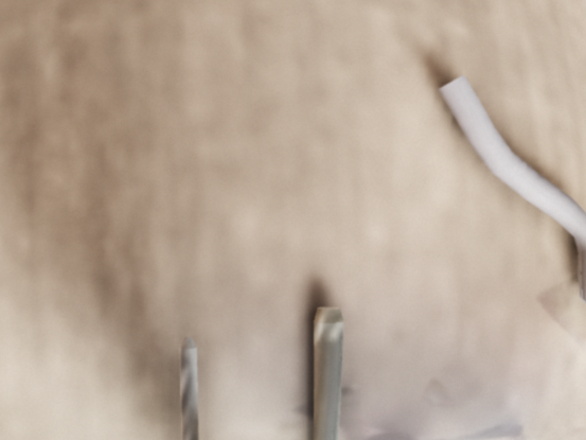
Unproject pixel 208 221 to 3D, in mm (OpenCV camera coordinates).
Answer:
(-28, 0, 162)

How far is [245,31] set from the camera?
17.3 cm

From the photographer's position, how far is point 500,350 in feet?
0.603

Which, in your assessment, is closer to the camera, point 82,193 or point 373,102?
point 82,193

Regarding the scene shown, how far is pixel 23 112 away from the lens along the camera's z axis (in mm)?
152

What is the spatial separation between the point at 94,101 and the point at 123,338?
0.084 m

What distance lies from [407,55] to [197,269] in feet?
0.384

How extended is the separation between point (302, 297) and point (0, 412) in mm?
115

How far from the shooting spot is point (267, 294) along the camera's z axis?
0.539 feet

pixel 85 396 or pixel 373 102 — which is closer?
pixel 85 396

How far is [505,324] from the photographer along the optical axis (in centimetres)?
18.5

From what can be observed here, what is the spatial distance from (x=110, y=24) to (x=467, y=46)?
142 millimetres

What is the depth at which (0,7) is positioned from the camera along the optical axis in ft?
0.506

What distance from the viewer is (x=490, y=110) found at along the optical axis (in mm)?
193

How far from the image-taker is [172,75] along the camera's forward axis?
6.50 inches

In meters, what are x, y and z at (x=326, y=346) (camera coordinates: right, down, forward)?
(0.012, 0.041, 0.156)
